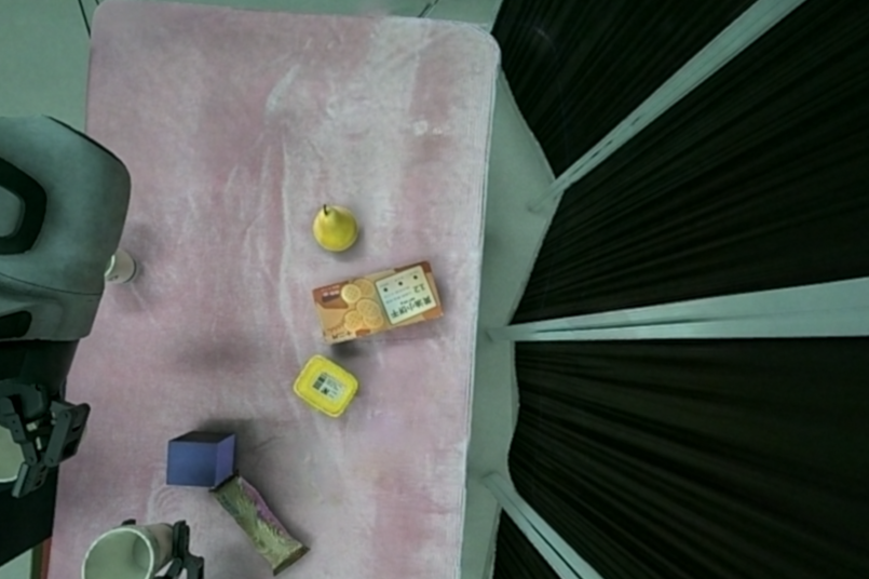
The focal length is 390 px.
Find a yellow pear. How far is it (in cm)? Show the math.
Position in the image: (334, 236)
Edge pixels: (315, 218), (356, 238)
Apparent size = √((356 − 315)² + (238 − 218)²) = 46 px
Real size ≈ 7.4 cm
Depth = focal length × real size / apparent size = 390 × 7.4 / 46 = 62.7 cm
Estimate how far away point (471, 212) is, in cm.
69.4
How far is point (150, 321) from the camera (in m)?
0.67
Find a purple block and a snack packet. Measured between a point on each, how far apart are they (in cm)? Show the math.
Purple block: pixel (207, 470), depth ≈ 60.2 cm
Snack packet: pixel (239, 498), depth ≈ 62.9 cm
Offset across the image ≈ 6.6 cm
Depth offset = 62.9 − 60.2 = 2.7 cm
Total distance = √(offset across the image² + depth offset²) = √(6.6² + 2.7²) = 7.1 cm
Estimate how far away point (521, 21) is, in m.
1.02
